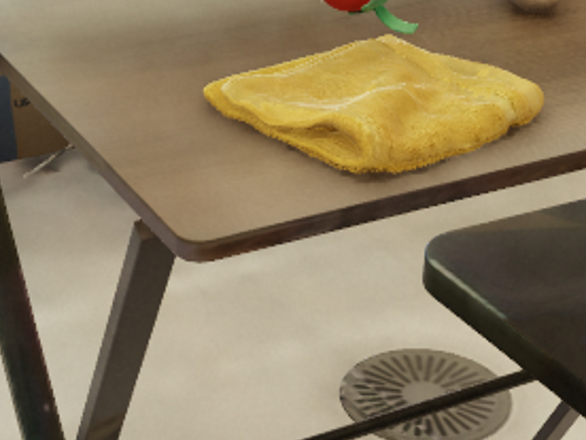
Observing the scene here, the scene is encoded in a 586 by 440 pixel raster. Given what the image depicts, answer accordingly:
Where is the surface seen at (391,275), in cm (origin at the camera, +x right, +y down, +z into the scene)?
(15.0, 8.4, 227.9)

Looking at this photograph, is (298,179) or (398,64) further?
(398,64)

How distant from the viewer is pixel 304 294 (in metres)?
2.220

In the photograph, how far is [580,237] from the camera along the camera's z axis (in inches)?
29.86

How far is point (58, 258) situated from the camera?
229.3 cm

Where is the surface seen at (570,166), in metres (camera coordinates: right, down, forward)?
(0.188, -0.036, 1.015)

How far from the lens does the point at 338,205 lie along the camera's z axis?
93.5 cm

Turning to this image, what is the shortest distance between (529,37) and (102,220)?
1312 millimetres

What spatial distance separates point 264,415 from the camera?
1946 millimetres

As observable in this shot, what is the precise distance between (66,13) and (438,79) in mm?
329

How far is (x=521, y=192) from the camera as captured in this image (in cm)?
254.3

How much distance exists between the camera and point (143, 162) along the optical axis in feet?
3.217

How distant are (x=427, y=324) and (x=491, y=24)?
3.227 feet

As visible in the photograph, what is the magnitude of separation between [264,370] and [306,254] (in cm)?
33.4

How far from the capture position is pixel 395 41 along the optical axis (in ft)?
3.683

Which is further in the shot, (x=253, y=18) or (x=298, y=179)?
(x=253, y=18)
